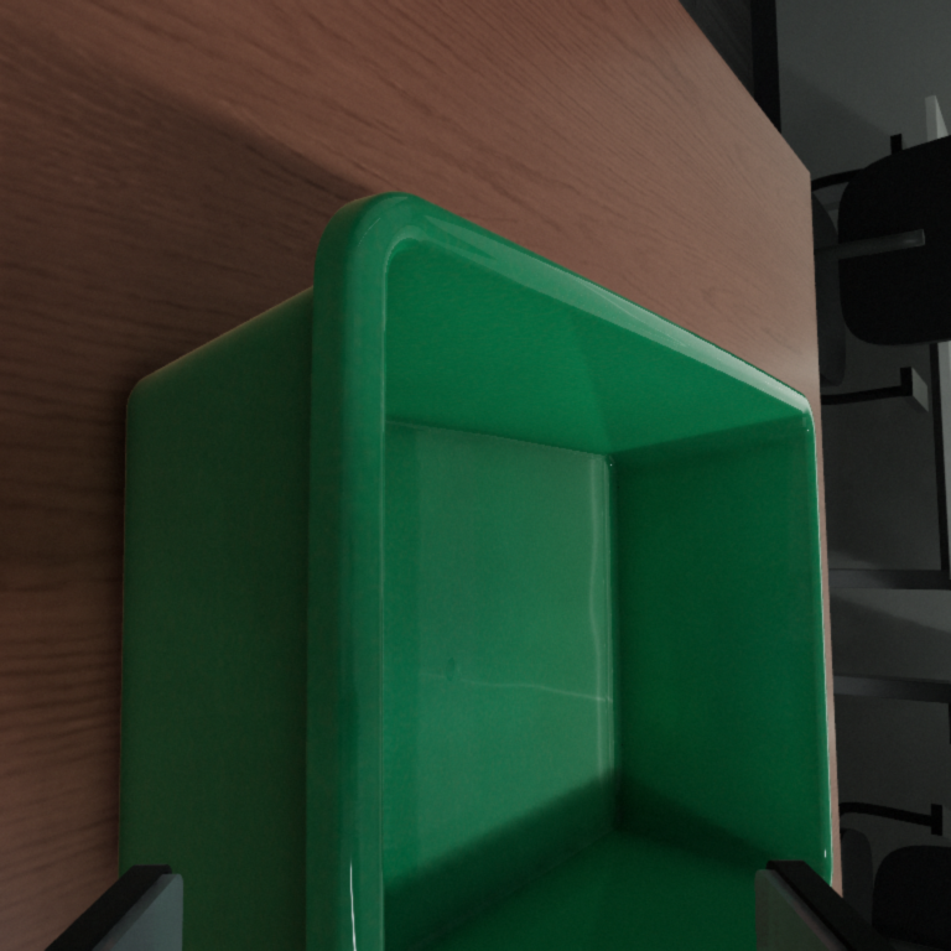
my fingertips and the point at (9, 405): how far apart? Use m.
0.197
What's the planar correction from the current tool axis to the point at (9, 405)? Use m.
left: 0.134, up: 0.103
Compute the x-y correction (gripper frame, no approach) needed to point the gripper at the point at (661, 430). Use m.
right: 0.110, up: 0.127
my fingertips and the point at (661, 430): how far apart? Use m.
0.390
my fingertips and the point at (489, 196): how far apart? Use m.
0.399
